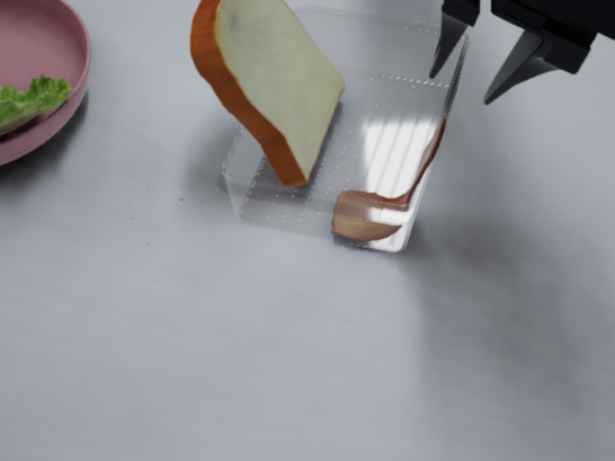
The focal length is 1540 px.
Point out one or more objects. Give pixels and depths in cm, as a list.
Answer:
- bread slice (292, 131): 106.4 cm

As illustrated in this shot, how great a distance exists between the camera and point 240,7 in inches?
41.30

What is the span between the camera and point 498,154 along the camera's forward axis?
1.105 meters

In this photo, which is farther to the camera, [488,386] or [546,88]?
[546,88]

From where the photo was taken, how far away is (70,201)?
108.5 cm

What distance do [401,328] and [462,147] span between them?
17.7 cm

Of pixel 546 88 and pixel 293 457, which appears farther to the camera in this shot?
pixel 546 88

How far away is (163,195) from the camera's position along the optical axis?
1086 millimetres

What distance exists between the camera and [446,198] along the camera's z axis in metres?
1.076

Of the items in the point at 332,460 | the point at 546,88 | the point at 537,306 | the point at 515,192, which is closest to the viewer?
the point at 332,460

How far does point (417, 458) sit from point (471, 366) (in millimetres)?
79

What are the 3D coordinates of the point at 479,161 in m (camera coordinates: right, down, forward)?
(0.123, -0.049, 1.101)

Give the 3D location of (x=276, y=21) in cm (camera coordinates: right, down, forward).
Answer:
(-2.2, -14.6, 107.9)

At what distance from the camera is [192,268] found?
103.7 cm

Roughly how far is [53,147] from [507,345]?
1.209ft

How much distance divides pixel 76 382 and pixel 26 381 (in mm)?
32

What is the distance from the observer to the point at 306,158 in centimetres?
107.4

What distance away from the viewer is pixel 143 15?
122.6cm
